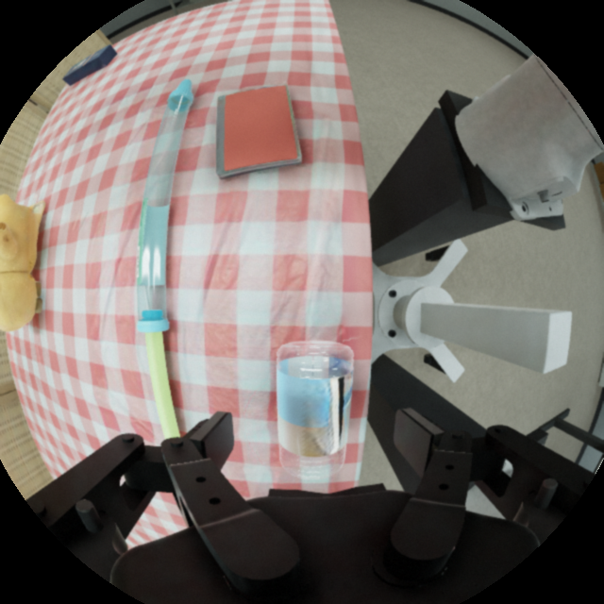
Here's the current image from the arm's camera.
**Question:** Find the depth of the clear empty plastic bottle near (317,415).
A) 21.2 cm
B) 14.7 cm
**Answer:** B

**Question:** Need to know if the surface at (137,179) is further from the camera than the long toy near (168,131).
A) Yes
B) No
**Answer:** A

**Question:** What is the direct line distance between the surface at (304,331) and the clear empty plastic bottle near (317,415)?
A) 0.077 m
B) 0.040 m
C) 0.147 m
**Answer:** A

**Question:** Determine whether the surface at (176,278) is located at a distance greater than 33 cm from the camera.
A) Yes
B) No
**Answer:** B

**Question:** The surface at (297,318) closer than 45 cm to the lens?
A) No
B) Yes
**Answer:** B

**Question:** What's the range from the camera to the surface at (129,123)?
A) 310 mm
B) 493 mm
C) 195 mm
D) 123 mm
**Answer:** C

